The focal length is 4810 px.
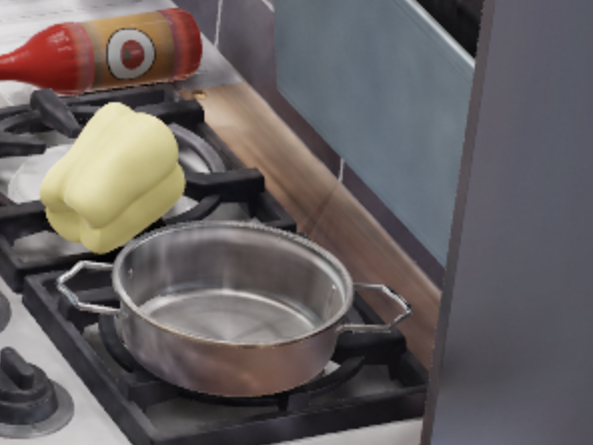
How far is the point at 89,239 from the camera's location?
2036 mm

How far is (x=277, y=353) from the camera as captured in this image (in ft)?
6.33

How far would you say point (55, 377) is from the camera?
1982 millimetres

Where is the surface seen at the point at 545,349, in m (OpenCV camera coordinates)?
(0.101, 0.051, 1.947)

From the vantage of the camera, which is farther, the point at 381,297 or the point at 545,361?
the point at 381,297

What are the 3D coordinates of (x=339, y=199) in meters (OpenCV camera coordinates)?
(0.019, -0.010, 2.158)

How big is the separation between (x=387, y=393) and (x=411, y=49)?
0.471 ft

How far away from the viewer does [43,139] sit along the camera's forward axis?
7.071ft

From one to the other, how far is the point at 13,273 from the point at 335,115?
0.16 metres

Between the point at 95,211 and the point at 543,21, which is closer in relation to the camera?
the point at 543,21

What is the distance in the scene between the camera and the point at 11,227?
205.6cm

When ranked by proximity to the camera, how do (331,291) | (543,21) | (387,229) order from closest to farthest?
1. (543,21)
2. (331,291)
3. (387,229)

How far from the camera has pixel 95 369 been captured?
1969mm

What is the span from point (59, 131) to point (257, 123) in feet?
0.39

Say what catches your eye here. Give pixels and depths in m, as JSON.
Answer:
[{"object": "silver pot", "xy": [241, 331], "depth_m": 1.986}, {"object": "yellow fruit", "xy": [139, 175], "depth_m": 2.031}]

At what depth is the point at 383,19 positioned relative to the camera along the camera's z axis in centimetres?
201.2

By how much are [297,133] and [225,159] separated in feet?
0.25

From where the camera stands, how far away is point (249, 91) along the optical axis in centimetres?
223.8
